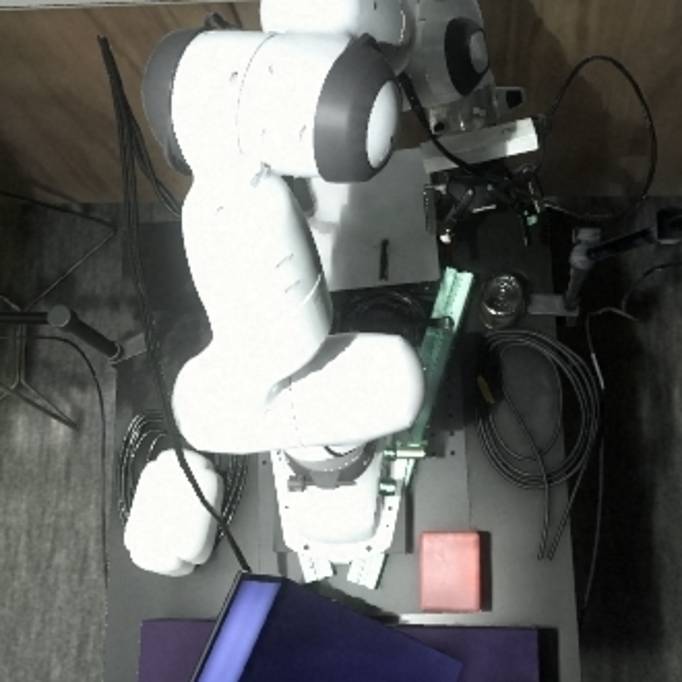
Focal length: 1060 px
**Question:** Give the 3D distance separating the metal container at (511,306) and the black cable coil at (581,397). Reply in plain English.
**Answer:** The vector from the metal container at (511,306) to the black cable coil at (581,397) has a length of 0.15 m.

**Question:** Give the 3D distance separating the surface at (269,435) and the surface at (9,416). Reply in plain English.
**Answer:** The vector from the surface at (269,435) to the surface at (9,416) has a length of 1.58 m.

**Question:** Give the 3D distance separating the surface at (19,463) and the surface at (75,569). Reply in plain English.
**Answer:** The vector from the surface at (19,463) to the surface at (75,569) has a length of 0.28 m.

**Question:** Give the 3D distance separating the surface at (439,408) and the surface at (298,476). Reply in plain English.
**Answer:** The vector from the surface at (439,408) to the surface at (298,476) has a length of 0.26 m.

**Question:** I'd like the distance from the camera to the black cable coil at (581,397). Reply in plain English.
**Answer:** The camera sees the black cable coil at (581,397) at a depth of 1.40 m.

**Question:** Give me the depth of the metal container at (511,306). Reply in plain English.
**Answer:** Looking through the camera, the metal container at (511,306) is about 1.39 m away.

**Question:** Which is more close to camera, the surface at (19,463) or the surface at (269,435)? Reply in plain English.
**Answer:** Of the surface at (19,463) and the surface at (269,435), the shallower in depth is the surface at (269,435).

**Question:** How far does the camera sit from the surface at (9,416)? Reply in plain English.
**Answer:** The distance between the lens and the surface at (9,416) is 2.44 m.

